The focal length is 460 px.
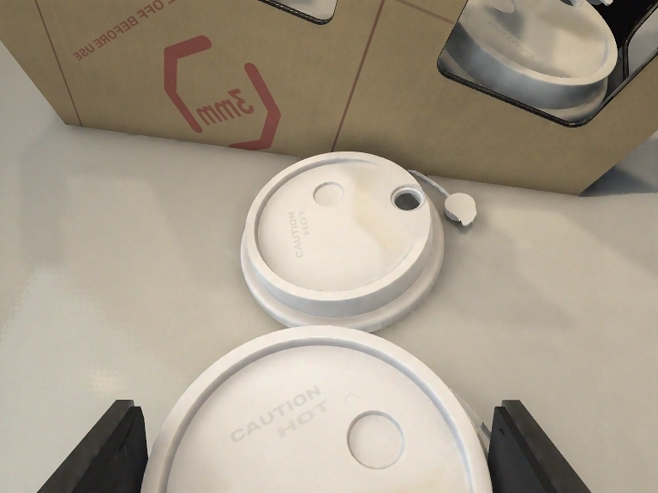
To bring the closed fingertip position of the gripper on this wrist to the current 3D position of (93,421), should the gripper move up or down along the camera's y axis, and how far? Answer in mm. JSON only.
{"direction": "down", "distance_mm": 19}

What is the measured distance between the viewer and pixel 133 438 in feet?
0.33

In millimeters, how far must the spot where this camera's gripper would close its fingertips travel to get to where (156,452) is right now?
37

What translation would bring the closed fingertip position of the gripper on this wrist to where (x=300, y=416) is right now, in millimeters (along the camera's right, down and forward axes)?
(-5, -5, 6)

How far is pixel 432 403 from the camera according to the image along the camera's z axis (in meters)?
0.12

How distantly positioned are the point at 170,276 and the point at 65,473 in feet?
0.43

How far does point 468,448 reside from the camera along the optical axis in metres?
0.11

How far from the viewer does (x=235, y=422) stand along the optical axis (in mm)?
114

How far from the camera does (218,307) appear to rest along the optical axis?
0.20 m

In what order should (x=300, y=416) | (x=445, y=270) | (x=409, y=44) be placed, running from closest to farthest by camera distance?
1. (x=300, y=416)
2. (x=409, y=44)
3. (x=445, y=270)

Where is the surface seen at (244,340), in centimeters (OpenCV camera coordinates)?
(-3.4, 3.8, 18.7)

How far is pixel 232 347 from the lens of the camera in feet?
0.61

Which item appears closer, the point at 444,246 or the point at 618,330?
the point at 618,330

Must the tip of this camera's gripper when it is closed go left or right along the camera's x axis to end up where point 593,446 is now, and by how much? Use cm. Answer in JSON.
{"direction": "right", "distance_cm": 8.8}

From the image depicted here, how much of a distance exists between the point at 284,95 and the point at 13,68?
0.819ft

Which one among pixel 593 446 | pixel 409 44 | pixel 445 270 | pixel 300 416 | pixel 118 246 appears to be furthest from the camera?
pixel 118 246

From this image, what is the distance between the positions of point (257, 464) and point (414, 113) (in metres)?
0.15

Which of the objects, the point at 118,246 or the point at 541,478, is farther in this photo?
the point at 118,246

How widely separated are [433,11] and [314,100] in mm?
66

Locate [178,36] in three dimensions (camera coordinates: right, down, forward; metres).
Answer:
(-0.065, -0.091, 0.200)

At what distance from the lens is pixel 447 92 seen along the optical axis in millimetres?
181

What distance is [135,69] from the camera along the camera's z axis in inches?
8.87

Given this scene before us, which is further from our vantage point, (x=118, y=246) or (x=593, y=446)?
(x=118, y=246)

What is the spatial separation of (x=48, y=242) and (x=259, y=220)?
0.380 ft

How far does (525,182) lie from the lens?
0.678 feet

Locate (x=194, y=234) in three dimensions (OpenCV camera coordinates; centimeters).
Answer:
(-6.4, -0.6, 22.2)

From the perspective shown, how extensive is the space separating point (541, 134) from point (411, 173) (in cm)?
6.1
